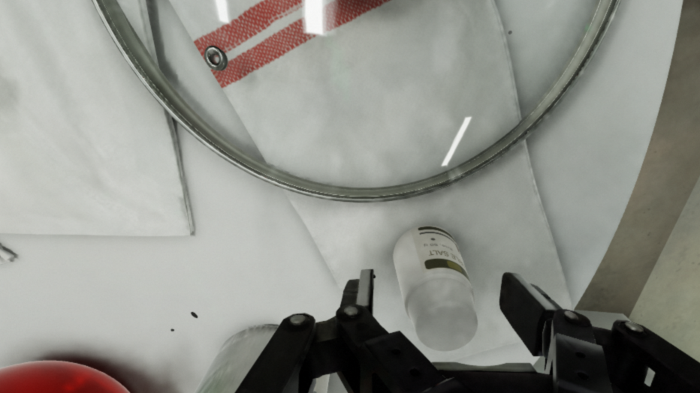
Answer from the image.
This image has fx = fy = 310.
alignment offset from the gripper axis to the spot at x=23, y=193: Left: 10in / up: 2in
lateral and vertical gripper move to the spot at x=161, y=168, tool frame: Left: 6in / up: 2in
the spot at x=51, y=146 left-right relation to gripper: Left
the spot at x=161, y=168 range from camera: 7in
